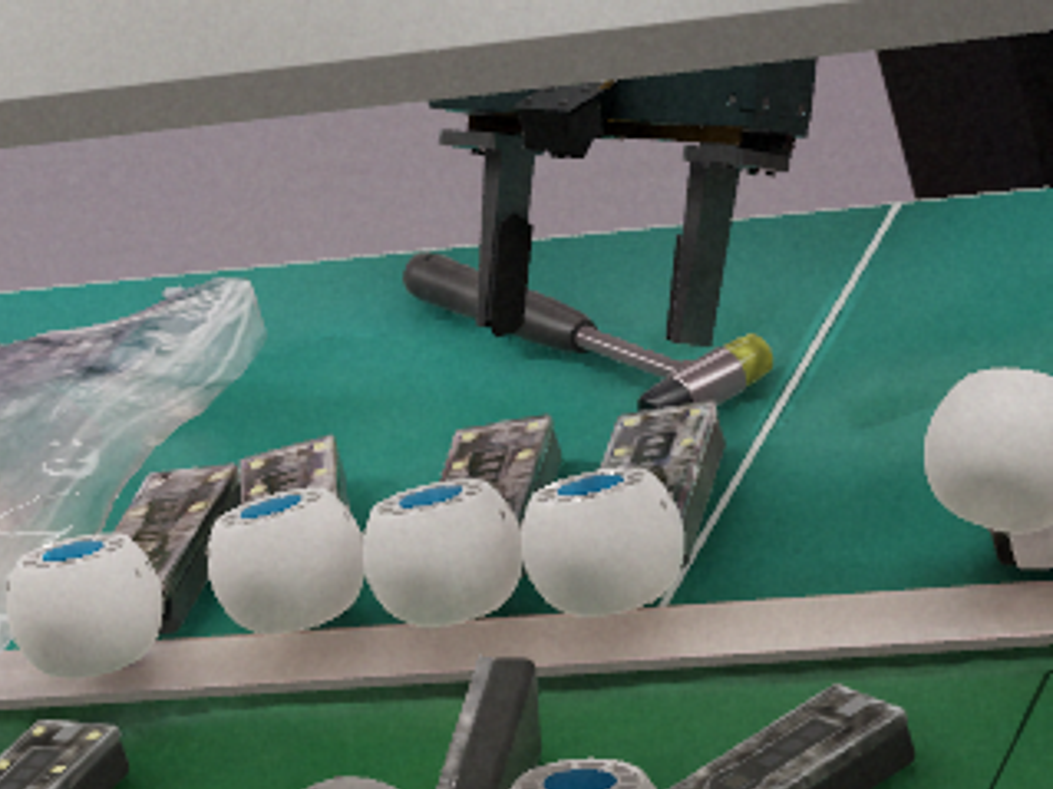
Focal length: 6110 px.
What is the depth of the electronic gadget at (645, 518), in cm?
255.8
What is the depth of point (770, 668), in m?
2.41
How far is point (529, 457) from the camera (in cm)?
256.3
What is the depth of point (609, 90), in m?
2.37
